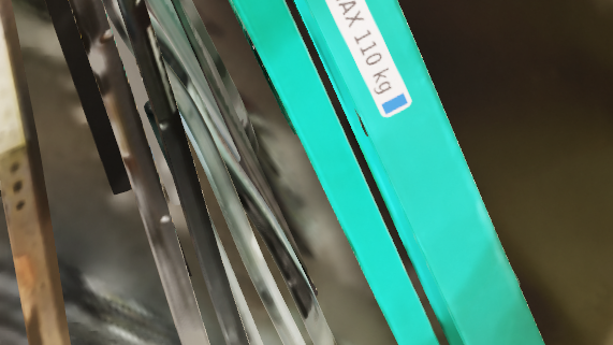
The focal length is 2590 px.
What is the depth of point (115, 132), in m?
2.384
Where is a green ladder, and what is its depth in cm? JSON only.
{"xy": [341, 18], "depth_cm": 240.0}
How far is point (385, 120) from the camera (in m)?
2.517
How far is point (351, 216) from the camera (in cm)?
260.1
